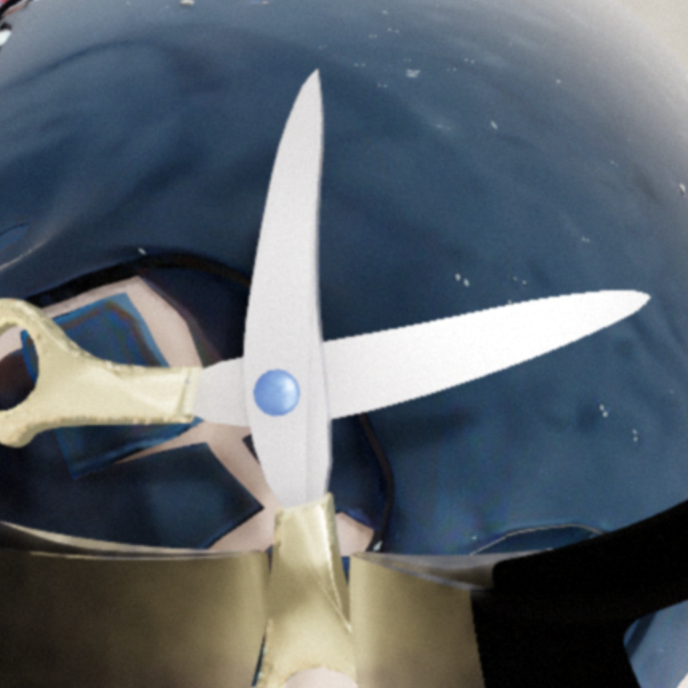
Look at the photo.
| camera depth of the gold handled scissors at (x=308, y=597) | 6.4 cm. |
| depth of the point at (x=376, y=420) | 13.3 cm. |
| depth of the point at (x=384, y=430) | 13.3 cm. |
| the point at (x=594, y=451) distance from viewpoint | 14.1 cm. |
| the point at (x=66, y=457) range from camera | 11.9 cm. |
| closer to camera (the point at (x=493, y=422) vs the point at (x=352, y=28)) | The point at (x=493, y=422). |
